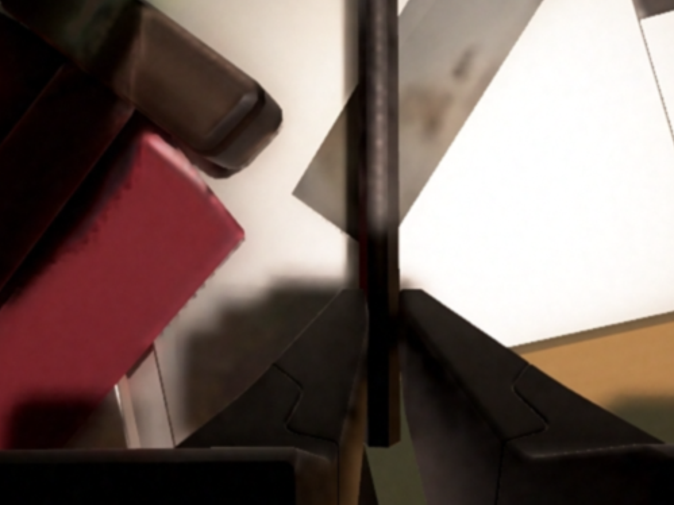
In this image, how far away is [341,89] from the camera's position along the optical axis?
0.179 metres

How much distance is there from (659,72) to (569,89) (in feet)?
0.083

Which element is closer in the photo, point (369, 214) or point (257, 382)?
point (257, 382)

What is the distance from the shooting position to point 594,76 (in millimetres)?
169

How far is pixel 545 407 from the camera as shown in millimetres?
64

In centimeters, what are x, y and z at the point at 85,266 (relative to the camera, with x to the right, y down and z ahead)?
(-7.7, 0.4, 18.7)

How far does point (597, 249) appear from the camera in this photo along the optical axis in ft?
0.552

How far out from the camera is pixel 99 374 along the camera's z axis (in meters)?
0.185

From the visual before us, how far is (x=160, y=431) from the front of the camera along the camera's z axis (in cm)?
19.1

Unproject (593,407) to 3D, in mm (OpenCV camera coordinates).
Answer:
(27, 16, 64)

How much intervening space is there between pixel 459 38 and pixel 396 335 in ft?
0.319

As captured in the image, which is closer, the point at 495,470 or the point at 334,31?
the point at 495,470

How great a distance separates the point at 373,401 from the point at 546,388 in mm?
46

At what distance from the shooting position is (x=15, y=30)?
18.4 centimetres

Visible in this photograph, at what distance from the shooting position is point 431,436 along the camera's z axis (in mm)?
84

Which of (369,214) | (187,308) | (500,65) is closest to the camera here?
(369,214)

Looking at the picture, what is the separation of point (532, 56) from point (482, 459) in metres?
0.140
